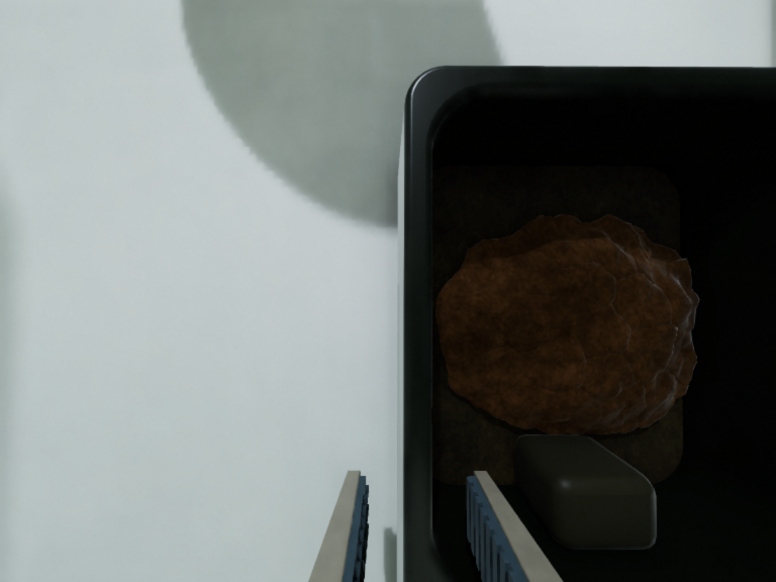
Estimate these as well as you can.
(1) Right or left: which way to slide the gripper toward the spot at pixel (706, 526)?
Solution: right
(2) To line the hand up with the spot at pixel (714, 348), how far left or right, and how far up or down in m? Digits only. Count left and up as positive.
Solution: [-0.136, 0.046]
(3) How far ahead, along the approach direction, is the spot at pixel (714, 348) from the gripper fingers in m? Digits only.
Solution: 0.029
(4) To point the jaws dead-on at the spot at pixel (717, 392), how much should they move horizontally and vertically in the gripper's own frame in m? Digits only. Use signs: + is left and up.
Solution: [-0.136, 0.026]
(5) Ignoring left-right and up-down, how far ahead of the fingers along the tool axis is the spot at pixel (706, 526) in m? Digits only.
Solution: 0.020
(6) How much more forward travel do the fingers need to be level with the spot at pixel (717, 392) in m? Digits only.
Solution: 0.029
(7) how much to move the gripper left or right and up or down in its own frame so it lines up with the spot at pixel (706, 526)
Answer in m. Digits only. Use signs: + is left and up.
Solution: [-0.119, -0.024]
